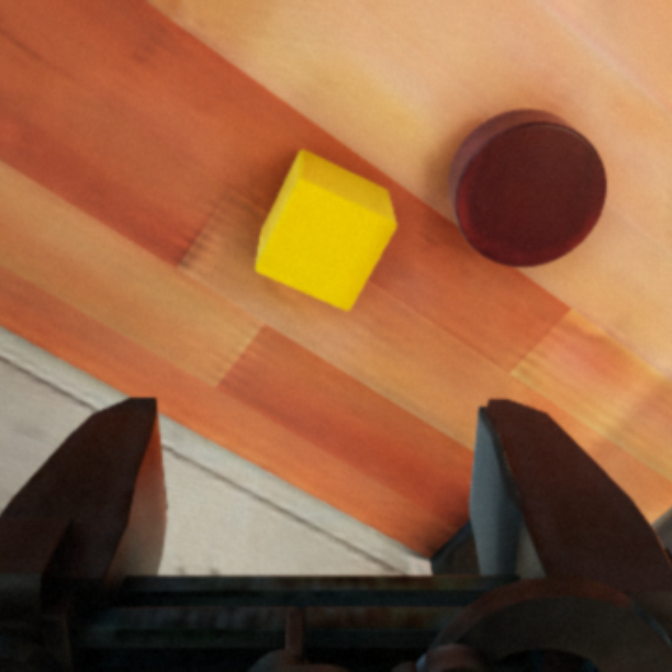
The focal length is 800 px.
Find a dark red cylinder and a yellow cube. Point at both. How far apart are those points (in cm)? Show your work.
Dark red cylinder: pixel (546, 165), depth ≈ 20.9 cm
Yellow cube: pixel (322, 210), depth ≈ 20.2 cm
Gap across the image ≈ 6.0 cm
Depth gap = 20.9 - 20.2 = 0.7 cm
Distance = √(gap across the image² + depth gap²) = √(6.0² + 0.7²) = 6.0 cm
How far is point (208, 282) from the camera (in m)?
0.242
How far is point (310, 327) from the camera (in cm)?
25.0
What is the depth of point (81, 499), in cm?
11.2
